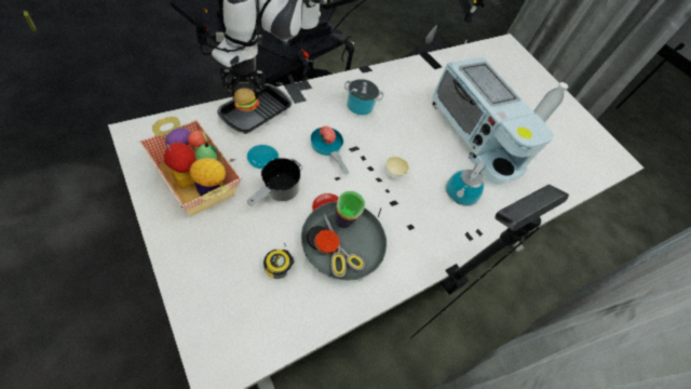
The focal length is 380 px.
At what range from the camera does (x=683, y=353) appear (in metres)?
0.424

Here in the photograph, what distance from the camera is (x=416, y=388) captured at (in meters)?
1.623

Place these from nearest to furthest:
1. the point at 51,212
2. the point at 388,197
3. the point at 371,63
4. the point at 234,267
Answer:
the point at 234,267 < the point at 388,197 < the point at 51,212 < the point at 371,63

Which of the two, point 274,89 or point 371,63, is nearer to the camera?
point 274,89

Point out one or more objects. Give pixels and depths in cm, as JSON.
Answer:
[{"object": "teal pan", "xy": [334, 153], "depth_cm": 128.0}, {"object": "tape measure", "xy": [282, 262], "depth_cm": 101.3}, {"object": "toy burger", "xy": [246, 97], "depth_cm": 123.1}, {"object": "light blue toaster oven", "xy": [465, 95], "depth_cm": 132.2}, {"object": "water bottle", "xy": [547, 109], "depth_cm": 139.8}, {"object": "large grey disc", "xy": [371, 252], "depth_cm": 111.3}]

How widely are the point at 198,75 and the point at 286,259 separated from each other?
1.920 m

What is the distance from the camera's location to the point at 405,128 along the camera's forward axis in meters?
1.442

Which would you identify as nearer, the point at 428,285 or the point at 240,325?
the point at 240,325

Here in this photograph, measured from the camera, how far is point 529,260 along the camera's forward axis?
208.5cm

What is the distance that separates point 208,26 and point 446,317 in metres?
1.661

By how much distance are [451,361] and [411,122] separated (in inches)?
42.32

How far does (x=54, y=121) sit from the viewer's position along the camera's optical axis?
2.092 metres

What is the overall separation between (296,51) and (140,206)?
867mm

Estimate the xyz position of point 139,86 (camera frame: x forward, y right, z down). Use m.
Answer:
(2.340, -1.260, -0.658)

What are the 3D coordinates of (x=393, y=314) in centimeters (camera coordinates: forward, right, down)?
(178.8, 22.5, 56.4)

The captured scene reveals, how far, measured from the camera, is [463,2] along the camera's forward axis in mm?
1415

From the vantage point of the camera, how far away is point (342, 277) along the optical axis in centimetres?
105.2

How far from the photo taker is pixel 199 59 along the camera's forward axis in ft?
8.419
